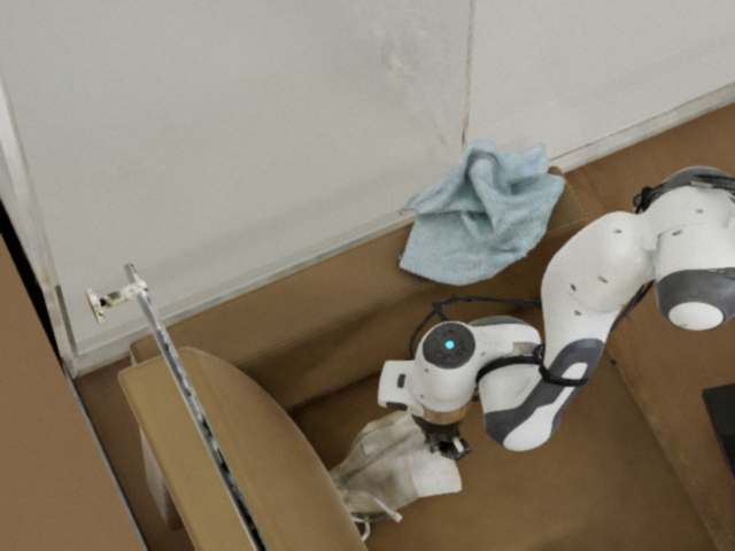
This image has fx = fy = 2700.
Q: Please report the distance between the lens and the light blue cloth at x=467, y=240. Tell me briefly.
A: 3.96 m from the camera.
Q: So how far is the spot at x=480, y=475 from the light blue cloth at x=467, y=240? Tell me briefly.
A: About 0.37 m, straight-line.
Q: Distance of the spot at x=229, y=338 from the lens? Tell me briefly.
A: Estimated at 3.91 m.
Q: What's the depth of the spot at x=593, y=324 in this frame? Tell me briefly.
A: It's roughly 3.50 m from the lens.
Q: camera to the spot at x=265, y=397 distance pls
Tell me briefly.
A: Roughly 3.91 m.
Q: Could you check which is nearer to the camera, the spot at x=244, y=309 or the spot at x=686, y=393? Tell me briefly.
A: The spot at x=244, y=309 is the nearer one.
Q: Give me the depth of the spot at x=489, y=271. Tell me briefly.
A: 3.94 m from the camera.
